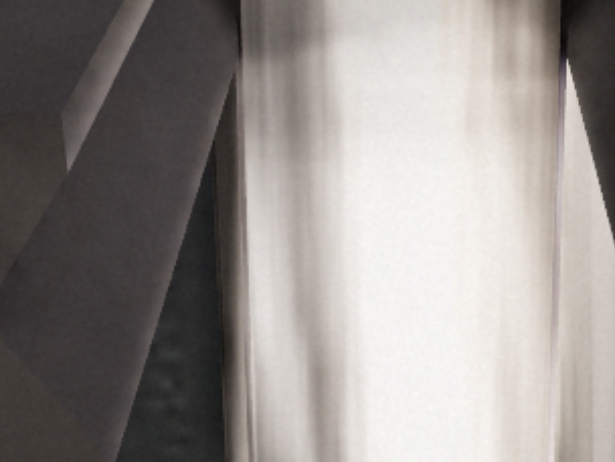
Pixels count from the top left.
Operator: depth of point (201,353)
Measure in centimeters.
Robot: Around 21.4 centimeters.
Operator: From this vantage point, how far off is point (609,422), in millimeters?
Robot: The camera is 176 millimeters from point (609,422).
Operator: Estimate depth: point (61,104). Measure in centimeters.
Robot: The depth is 6.2 centimeters.
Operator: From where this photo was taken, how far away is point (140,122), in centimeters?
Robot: Roughly 9.2 centimeters.
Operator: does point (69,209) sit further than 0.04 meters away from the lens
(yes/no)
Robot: yes
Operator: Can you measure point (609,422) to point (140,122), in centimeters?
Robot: They're about 10.0 centimeters apart.
